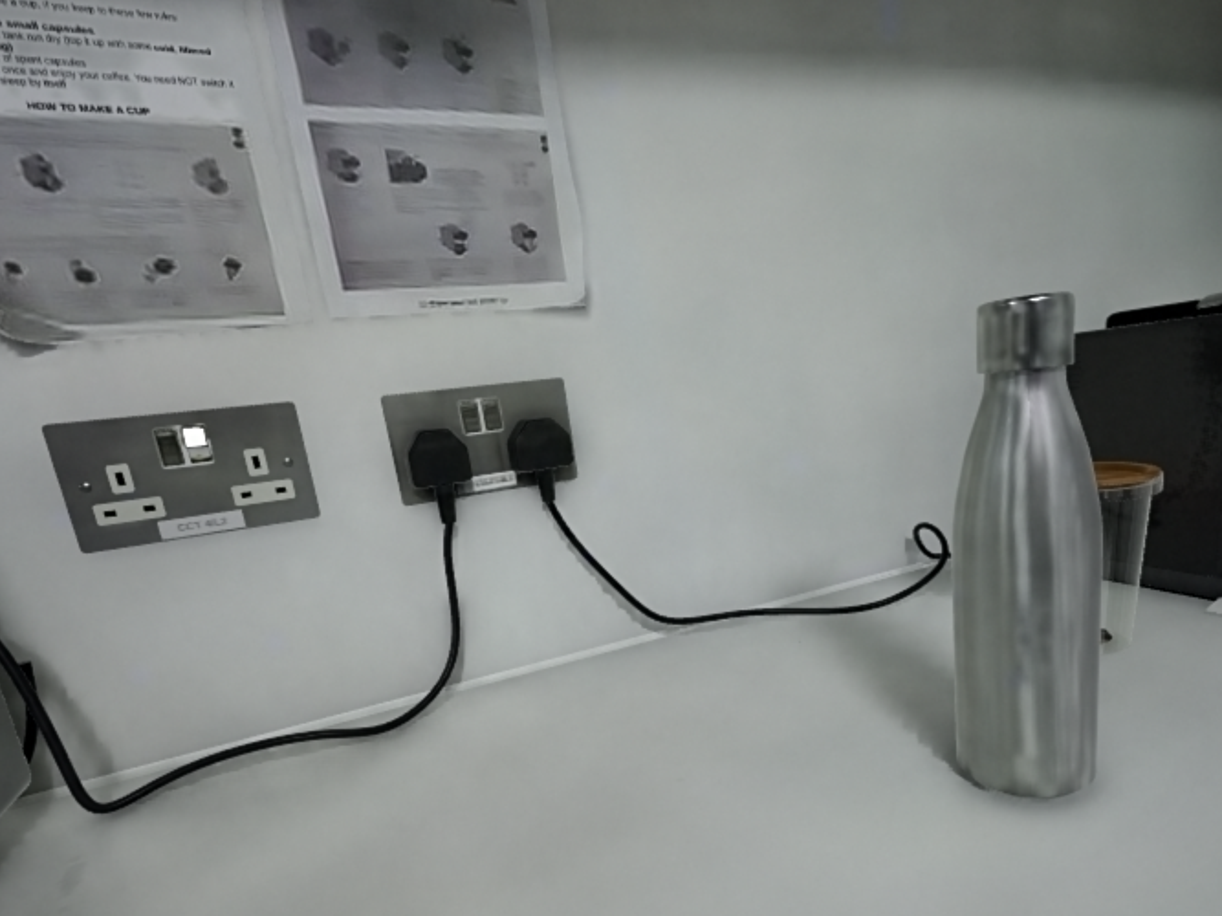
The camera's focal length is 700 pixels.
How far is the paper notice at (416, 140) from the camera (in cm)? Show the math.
True size ≈ 20.1 cm
Edges: (295, 160), (562, 117)
Apparent size = sqrt((562 - 295)^2 + (160 - 117)^2) = 270 px
Distance from the camera = focal length * true size / apparent size = 700 * 20.1 / 270 = 52.1 cm
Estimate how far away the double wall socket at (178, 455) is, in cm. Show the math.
True size ≈ 8.7 cm
Edges: (172, 412), (191, 536)
Apparent size = sqrt((191 - 172)^2 + (536 - 412)^2) = 125 px
Distance from the camera = focal length * true size / apparent size = 700 * 8.7 / 125 = 48.7 cm
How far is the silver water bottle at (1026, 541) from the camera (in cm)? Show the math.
True size ≈ 21.3 cm
Edges: (1026, 370), (1026, 798)
Apparent size = 798 - 370 = 428 px
Distance from the camera = focal length * true size / apparent size = 700 * 21.3 / 428 = 34.8 cm
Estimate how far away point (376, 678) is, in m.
0.573
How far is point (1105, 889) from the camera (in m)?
0.301
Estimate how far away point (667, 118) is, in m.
0.601
